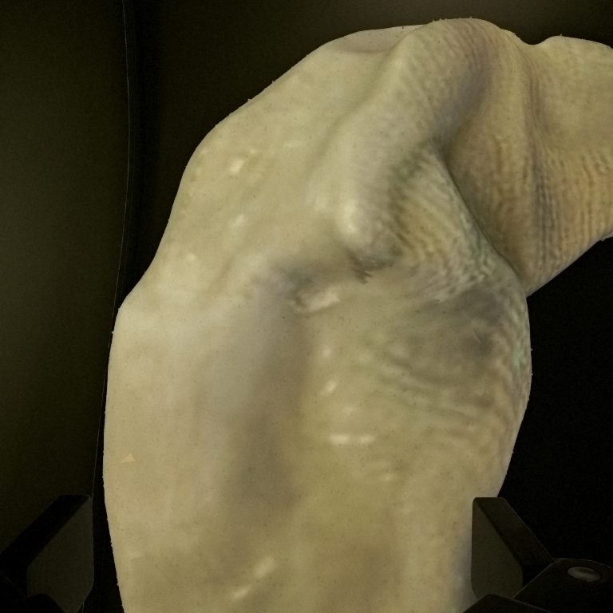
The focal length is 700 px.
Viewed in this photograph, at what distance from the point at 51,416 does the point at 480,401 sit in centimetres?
15.7

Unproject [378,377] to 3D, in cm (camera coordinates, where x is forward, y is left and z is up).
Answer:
(20.6, -2.1, -2.1)

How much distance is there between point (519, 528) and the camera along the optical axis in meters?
0.136

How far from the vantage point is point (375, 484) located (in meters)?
0.207

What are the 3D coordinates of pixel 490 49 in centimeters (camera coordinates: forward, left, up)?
(20.2, -5.3, 7.4)

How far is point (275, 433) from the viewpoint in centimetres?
21.7

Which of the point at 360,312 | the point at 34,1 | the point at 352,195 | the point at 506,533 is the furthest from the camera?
the point at 34,1

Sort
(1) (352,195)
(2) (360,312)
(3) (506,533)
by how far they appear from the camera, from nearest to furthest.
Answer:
(3) (506,533) < (1) (352,195) < (2) (360,312)

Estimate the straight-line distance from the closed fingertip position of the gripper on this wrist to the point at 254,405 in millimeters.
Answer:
51

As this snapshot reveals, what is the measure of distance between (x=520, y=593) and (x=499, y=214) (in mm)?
118

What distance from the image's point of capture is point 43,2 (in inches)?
9.72

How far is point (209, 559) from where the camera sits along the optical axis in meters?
0.217

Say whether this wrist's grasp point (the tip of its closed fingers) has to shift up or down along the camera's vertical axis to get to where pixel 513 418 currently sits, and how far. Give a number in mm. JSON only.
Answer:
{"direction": "up", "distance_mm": 20}

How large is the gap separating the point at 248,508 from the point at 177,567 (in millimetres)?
33

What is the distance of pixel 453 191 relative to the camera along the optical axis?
18.3 cm

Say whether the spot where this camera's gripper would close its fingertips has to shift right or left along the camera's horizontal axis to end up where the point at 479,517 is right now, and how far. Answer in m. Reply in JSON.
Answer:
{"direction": "right", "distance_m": 0.042}

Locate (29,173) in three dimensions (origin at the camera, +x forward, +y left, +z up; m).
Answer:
(0.252, 0.099, 0.048)

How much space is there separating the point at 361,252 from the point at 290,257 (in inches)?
1.07

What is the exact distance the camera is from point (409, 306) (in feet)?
0.640

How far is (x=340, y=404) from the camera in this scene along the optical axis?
0.211 metres

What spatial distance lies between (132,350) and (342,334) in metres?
0.069

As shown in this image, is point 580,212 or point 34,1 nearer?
point 580,212

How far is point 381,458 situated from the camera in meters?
0.206

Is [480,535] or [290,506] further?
[290,506]

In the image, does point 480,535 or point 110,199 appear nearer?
point 480,535

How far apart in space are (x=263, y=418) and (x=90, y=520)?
71 millimetres

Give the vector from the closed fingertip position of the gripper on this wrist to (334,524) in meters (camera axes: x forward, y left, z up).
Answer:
(0.043, -0.014, -0.015)
